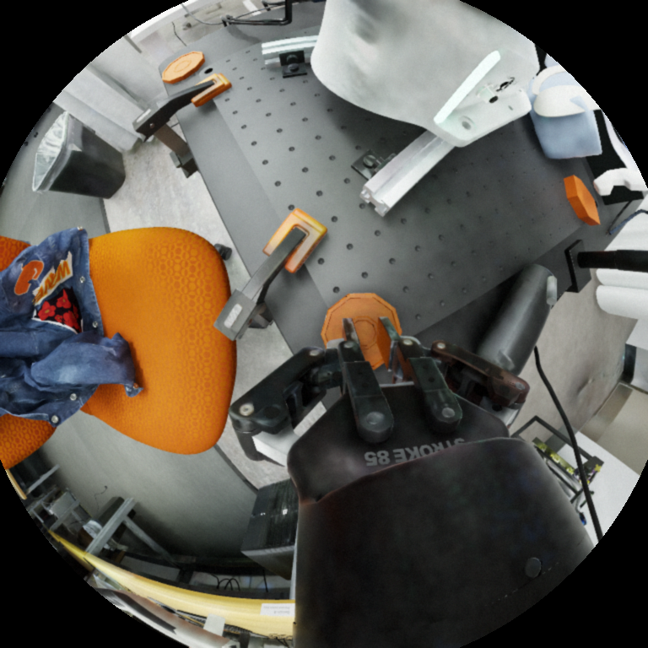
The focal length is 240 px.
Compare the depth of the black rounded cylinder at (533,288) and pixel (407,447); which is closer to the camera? Pixel (407,447)
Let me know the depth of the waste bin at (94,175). 609 millimetres
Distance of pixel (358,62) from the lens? 85 millimetres
